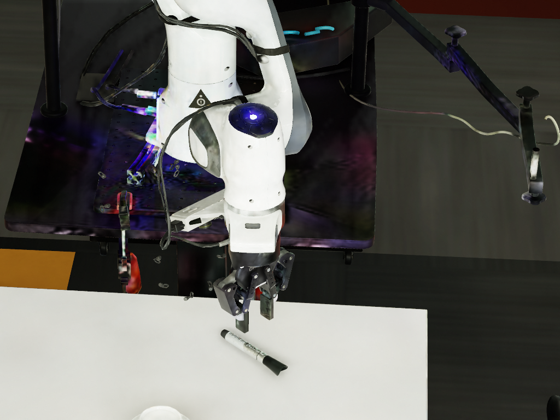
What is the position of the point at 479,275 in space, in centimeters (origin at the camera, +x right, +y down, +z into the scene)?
(44.6, 14.8, 443.4)

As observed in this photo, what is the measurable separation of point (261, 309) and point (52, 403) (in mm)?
339

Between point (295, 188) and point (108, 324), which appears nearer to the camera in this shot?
point (108, 324)

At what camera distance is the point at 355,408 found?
113.54 inches

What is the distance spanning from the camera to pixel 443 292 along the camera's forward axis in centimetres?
437.9

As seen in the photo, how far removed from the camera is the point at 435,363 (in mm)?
4164

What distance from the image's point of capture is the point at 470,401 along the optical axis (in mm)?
4059

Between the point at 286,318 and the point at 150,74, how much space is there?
68.3 centimetres

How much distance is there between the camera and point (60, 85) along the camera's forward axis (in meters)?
3.534

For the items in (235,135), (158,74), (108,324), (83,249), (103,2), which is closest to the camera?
(235,135)

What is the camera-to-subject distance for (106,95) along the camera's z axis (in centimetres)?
350.1

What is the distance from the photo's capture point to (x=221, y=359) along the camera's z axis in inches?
117.09

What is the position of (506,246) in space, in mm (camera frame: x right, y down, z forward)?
(518, 83, 4535)

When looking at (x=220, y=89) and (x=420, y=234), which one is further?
(x=420, y=234)

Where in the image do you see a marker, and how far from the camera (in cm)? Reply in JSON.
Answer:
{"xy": [249, 348], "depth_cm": 297.0}

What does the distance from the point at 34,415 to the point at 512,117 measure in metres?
0.861

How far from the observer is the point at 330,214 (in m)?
3.210

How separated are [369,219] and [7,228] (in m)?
0.583
